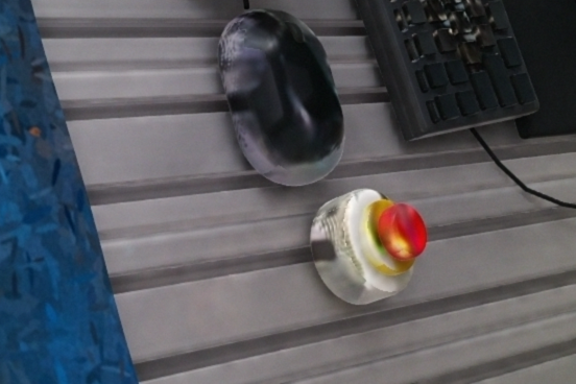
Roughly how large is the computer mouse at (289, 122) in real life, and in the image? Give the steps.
Real span ≈ 9.0 cm
Edges: (258, 9), (306, 184)
Apparent span = sqrt((306 - 258)^2 + (184 - 9)^2) = 181 px
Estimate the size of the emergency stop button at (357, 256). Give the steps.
Real span ≈ 5.5 cm
Edges: (339, 297), (386, 196)
Apparent span = sqrt((386 - 339)^2 + (297 - 196)^2) = 111 px
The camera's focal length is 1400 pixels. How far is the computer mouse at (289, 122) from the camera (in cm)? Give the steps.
Depth = focal length * real span / apparent span = 1400 * 9.0 / 181 = 69.6 cm
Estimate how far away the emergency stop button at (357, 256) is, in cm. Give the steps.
Depth = focal length * real span / apparent span = 1400 * 5.5 / 111 = 69.4 cm
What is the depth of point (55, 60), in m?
0.633
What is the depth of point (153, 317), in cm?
62.5
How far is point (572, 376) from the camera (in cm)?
81.1
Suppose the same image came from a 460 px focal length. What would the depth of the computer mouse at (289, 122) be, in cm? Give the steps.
Depth = focal length * real span / apparent span = 460 * 9.0 / 181 = 22.9 cm
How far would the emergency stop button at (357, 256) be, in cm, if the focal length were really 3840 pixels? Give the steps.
Depth = focal length * real span / apparent span = 3840 * 5.5 / 111 = 190.3 cm
